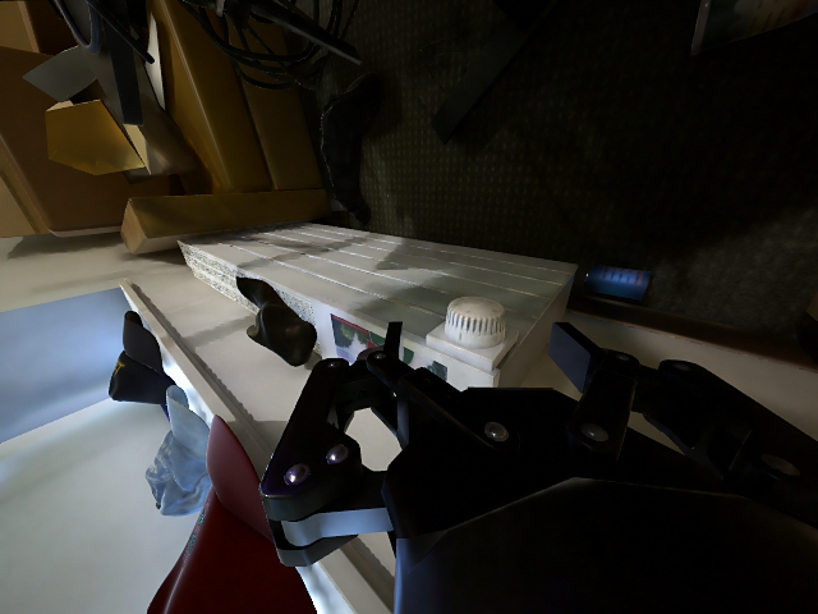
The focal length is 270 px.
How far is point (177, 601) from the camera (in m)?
0.221
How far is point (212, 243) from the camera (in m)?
0.794
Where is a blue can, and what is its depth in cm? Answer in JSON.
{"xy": [626, 288], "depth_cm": 60.5}
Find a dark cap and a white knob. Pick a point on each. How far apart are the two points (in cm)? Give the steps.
Dark cap: at (131, 374), depth ~ 59.7 cm
White knob: at (487, 316), depth ~ 26.2 cm
Gap in the image plane ~ 71.4 cm
Depth gap = 59.7 - 26.2 = 33.5 cm
Straight-line distance = sqrt(gap in the image plane**2 + depth gap**2) = sqrt(71.4**2 + 33.5**2) = 78.9 cm
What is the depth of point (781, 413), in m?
0.369
